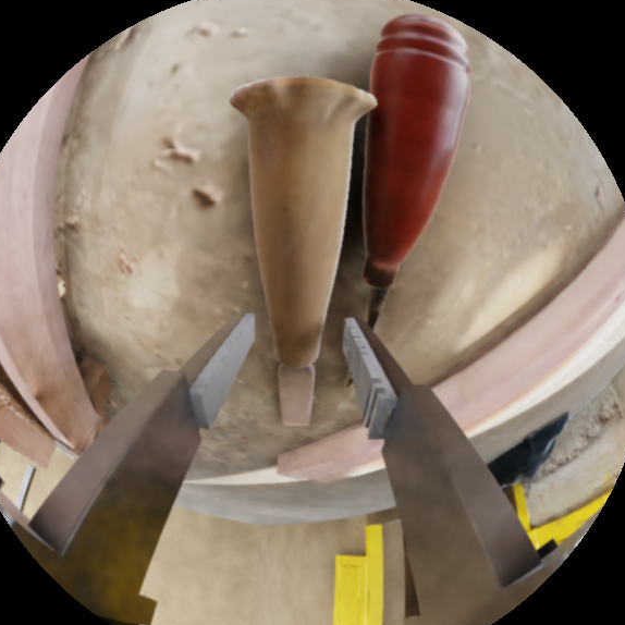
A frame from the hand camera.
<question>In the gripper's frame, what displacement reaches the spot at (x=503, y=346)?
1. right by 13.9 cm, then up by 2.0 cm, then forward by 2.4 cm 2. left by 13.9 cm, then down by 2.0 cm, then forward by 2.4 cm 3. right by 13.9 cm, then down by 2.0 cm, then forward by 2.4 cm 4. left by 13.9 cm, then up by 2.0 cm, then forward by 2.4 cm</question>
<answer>3</answer>
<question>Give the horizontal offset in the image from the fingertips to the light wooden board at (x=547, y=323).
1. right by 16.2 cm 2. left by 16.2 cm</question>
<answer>1</answer>
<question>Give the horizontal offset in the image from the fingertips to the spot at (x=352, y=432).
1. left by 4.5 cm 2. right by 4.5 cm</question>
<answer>2</answer>
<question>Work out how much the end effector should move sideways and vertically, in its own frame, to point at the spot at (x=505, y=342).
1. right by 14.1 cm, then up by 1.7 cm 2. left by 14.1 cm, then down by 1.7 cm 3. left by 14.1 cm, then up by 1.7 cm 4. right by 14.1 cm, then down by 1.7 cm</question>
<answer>4</answer>
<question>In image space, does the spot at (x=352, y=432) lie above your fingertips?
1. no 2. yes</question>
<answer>1</answer>
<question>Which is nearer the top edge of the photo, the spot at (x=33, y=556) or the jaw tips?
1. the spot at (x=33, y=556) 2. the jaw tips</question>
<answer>2</answer>
